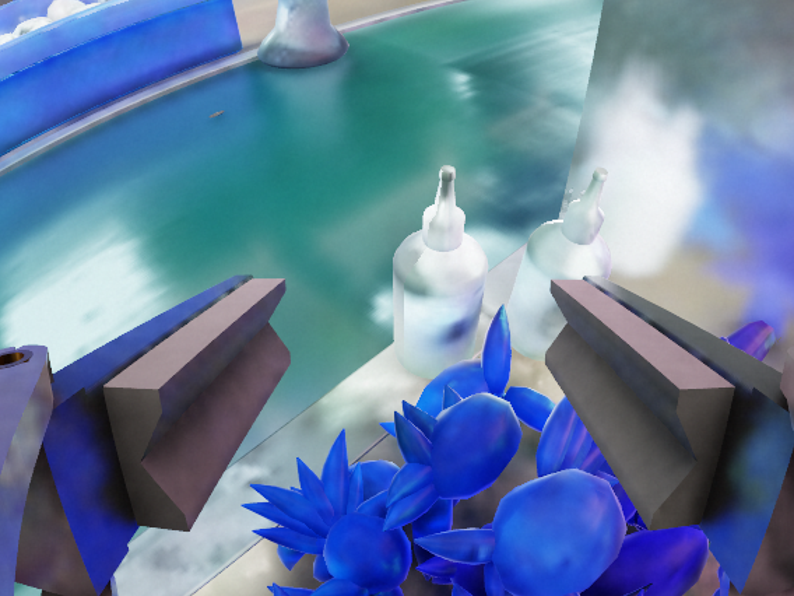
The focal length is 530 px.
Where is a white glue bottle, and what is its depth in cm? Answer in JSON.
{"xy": [424, 290], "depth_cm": 19.5}
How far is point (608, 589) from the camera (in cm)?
15.3
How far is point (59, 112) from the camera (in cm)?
39.4
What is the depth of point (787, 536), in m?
0.044
